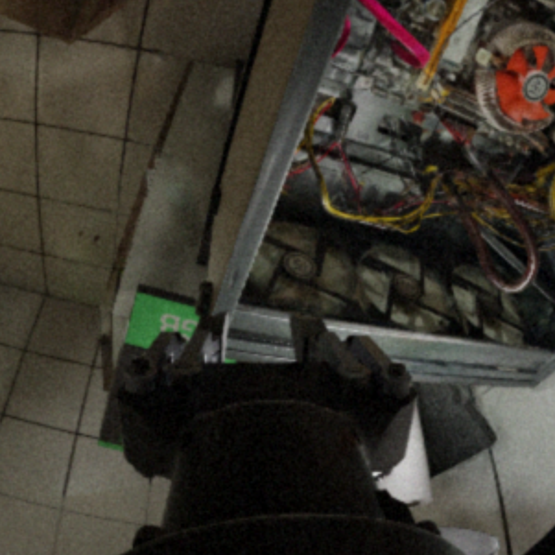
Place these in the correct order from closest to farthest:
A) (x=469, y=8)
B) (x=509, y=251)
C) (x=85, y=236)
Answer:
(x=469, y=8) < (x=509, y=251) < (x=85, y=236)

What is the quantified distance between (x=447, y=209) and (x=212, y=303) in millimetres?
297

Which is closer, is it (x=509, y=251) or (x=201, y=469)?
(x=201, y=469)

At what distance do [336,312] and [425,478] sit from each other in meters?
0.251

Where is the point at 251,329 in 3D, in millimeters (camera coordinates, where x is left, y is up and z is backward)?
(20, -40, -328)

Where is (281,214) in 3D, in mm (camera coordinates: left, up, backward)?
(-4, 67, -452)

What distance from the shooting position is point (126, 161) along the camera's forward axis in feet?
4.165

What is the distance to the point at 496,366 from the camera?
0.412 m

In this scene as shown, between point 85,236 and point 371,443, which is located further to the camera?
point 85,236

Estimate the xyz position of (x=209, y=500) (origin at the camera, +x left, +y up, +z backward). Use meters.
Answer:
(0.011, -0.038, -0.065)

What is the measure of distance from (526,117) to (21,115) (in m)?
1.349

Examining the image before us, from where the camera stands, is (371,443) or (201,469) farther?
(371,443)

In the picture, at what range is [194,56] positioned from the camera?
103.2 centimetres

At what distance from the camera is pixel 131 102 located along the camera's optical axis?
1.118 meters

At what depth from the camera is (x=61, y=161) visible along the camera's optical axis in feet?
4.082

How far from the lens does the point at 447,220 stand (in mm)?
466

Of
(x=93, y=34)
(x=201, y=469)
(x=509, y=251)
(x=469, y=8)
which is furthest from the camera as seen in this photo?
(x=93, y=34)

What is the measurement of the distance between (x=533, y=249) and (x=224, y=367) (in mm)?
310

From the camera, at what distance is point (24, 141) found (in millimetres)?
1169

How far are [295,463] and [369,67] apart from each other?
0.333m

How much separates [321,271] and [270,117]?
0.702ft

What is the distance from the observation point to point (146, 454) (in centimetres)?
11.1

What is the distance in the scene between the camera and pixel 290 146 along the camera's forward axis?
0.211 metres
